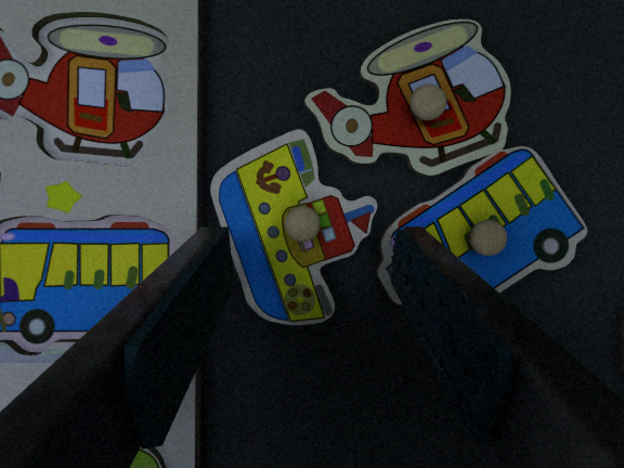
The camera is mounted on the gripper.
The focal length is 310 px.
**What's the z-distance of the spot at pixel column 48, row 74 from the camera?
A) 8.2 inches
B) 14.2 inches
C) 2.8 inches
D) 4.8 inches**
D

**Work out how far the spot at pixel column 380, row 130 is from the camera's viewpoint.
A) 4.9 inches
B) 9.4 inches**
A

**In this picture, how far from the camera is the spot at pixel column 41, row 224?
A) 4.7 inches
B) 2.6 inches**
A

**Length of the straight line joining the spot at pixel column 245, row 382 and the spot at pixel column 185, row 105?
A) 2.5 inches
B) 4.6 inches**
B

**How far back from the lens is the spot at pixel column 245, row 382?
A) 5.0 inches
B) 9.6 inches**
A

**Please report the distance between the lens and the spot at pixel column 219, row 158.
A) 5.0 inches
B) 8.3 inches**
A

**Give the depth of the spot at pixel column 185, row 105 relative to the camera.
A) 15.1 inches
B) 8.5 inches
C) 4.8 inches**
C

